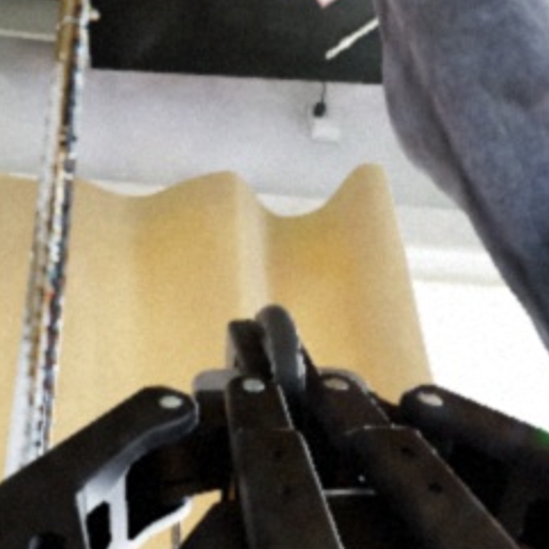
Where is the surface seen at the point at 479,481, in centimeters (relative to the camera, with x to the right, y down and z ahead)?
(4.2, 4.4, 12.8)

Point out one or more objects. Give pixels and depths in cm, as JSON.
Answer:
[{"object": "clothes rack", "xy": [44, 322], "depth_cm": 32.3}]

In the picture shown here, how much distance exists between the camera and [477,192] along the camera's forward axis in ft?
0.994

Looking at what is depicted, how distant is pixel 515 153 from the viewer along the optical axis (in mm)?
288

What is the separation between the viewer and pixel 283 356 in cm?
13.3

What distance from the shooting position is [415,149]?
1.260 feet

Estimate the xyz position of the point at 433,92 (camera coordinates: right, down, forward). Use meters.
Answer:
(0.076, -0.089, 0.330)

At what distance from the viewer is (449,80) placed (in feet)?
1.039

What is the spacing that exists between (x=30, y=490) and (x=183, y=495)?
0.040m

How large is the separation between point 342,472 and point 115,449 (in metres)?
0.042

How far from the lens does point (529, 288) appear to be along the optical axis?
0.278m

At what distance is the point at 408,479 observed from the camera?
9.3 cm

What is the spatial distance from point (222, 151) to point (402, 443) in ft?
4.730

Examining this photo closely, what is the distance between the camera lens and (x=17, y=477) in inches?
3.37

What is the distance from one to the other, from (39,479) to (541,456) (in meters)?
0.088
